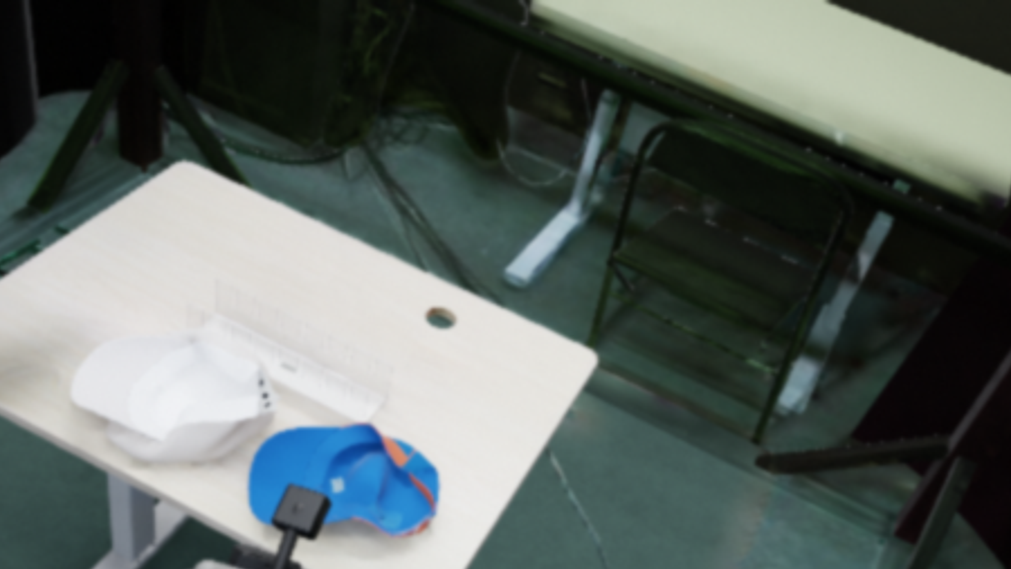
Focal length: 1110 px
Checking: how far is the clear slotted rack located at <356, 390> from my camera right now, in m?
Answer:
approximately 1.50m
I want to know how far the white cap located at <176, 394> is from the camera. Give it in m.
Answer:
approximately 1.50m
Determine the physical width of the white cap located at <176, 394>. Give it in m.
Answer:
approximately 0.23m
